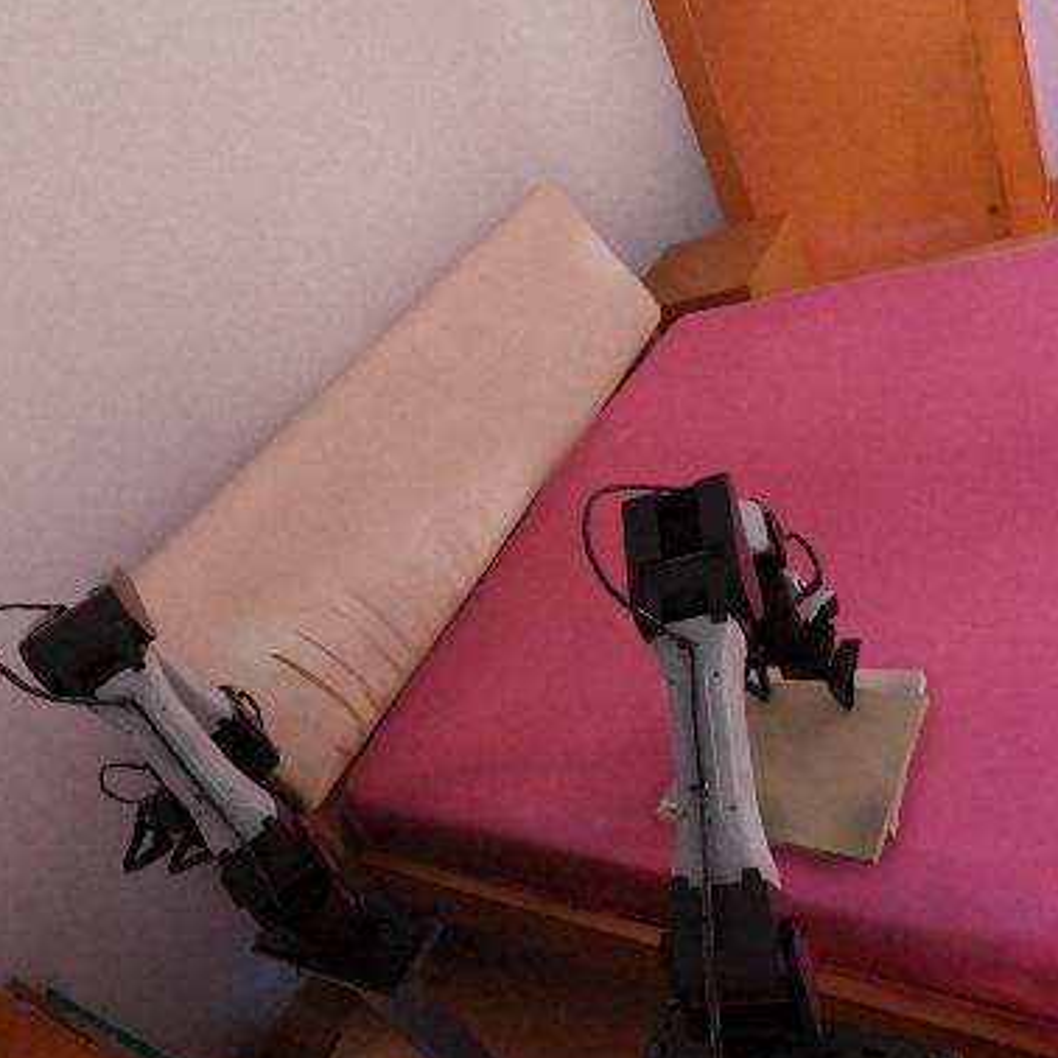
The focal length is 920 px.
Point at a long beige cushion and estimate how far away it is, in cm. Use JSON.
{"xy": [398, 429], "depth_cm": 171.4}
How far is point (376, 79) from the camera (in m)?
1.898
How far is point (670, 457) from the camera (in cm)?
175.0
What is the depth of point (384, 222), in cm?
189.4
